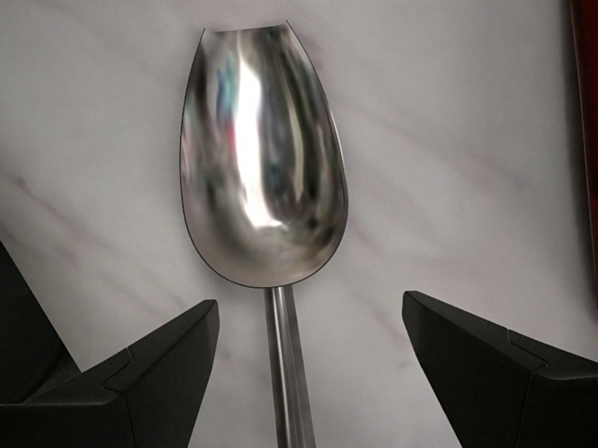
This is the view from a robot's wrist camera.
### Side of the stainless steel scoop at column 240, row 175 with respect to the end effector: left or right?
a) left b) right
a

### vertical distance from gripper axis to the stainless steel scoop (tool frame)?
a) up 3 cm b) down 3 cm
a

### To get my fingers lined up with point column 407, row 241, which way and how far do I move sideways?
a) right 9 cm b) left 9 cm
a

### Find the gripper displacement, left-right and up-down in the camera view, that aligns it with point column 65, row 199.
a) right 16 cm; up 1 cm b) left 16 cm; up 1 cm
b

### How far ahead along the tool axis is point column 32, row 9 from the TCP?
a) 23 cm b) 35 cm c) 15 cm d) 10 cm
c

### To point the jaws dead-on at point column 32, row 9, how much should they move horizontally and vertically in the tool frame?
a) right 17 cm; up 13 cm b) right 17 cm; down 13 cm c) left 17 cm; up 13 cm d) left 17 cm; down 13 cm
c

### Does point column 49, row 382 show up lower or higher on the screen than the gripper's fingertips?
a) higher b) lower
b

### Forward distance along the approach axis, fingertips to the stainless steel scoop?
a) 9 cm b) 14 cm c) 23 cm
b

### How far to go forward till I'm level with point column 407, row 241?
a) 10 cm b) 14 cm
b

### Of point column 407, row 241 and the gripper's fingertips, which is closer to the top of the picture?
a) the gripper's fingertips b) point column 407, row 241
b

